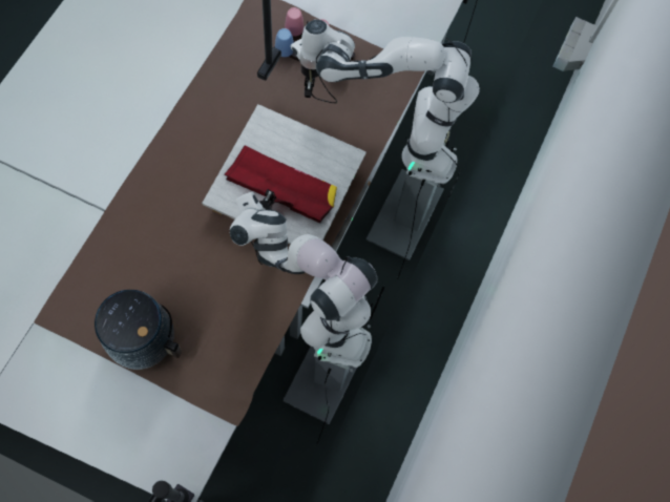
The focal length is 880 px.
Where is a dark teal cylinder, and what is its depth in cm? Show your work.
Pixel: (138, 315)
Edge pixels: (99, 340), (168, 317)
Apparent size = sqrt((168 - 99)^2 + (340 - 317)^2) = 73 px
Actual size: about 23.4 cm
Distance from the camera = focal length * actual size / apparent size = 880 * 23.4 / 73 = 282.1 cm
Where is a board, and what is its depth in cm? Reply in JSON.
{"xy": [333, 161], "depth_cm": 330.4}
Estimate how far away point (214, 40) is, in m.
3.558
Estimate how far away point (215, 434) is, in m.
3.007
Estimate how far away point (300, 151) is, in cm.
330.4
